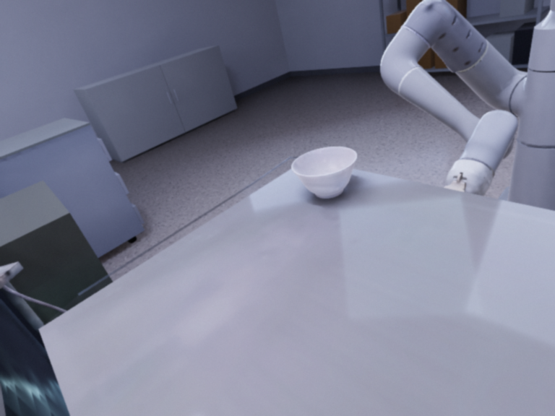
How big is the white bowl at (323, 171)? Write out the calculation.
True size ≈ 11.8 cm
Opposite edges: (305, 186), (351, 149)
Size in the image = sqrt((351 - 305)^2 + (186 - 149)^2) = 59 px
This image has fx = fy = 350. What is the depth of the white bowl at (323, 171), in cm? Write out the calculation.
Distance from the camera = focal length * true size / size in the image = 350 * 11.8 / 59 = 70.0 cm
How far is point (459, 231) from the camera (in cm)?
50.9
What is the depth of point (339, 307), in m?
0.442
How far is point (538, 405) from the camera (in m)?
0.300
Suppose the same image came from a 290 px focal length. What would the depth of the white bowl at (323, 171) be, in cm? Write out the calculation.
Distance from the camera = focal length * true size / size in the image = 290 * 11.8 / 59 = 58.0 cm
